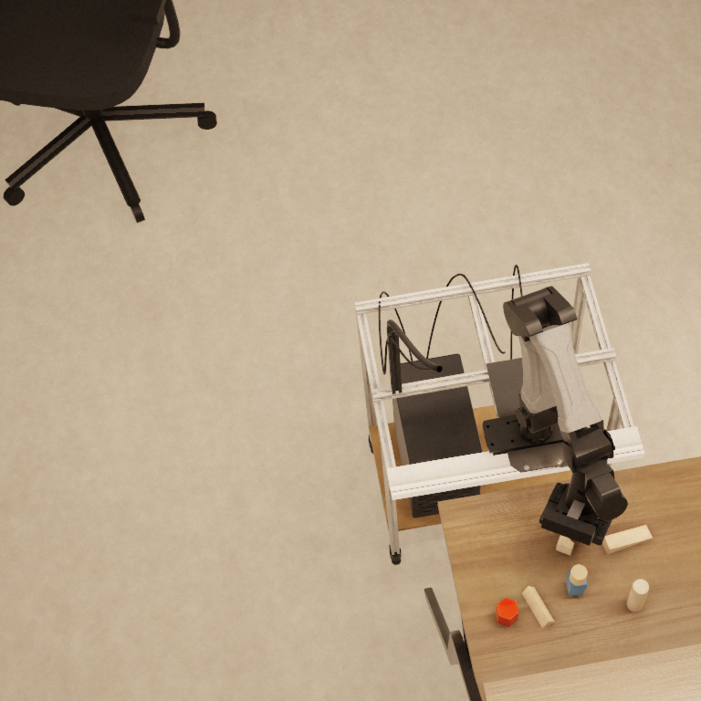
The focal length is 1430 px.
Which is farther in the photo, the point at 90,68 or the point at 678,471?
the point at 90,68

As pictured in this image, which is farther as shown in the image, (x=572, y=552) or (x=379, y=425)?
(x=379, y=425)

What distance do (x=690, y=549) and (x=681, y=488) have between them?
125 mm

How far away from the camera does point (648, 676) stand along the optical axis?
7.946ft

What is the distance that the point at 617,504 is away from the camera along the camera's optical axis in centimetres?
245.8

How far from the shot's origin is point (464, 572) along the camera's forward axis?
8.774 feet

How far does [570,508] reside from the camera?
2524 millimetres

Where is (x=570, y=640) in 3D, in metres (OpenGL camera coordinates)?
(0.399, -0.526, -2.598)

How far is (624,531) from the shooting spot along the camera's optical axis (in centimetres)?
268.3

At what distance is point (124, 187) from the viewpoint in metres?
3.944

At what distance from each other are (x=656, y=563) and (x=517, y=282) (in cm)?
67.3

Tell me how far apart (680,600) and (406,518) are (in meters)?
0.851

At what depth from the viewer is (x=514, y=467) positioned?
278.4cm

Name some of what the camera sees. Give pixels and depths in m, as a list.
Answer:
- tall plain wooden cylinder (634, 602): 2.580 m
- plain wooden block (624, 540): 2.672 m
- plain wooden triangular prism (528, 592): 2.629 m
- red hexagonal block (502, 609): 2.592 m

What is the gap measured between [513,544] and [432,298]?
1.895 feet

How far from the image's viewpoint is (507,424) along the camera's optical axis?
9.213 ft

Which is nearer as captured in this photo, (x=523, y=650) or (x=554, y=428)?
(x=523, y=650)

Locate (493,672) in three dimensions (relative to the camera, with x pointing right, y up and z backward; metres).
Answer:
(0.257, -0.580, -2.577)
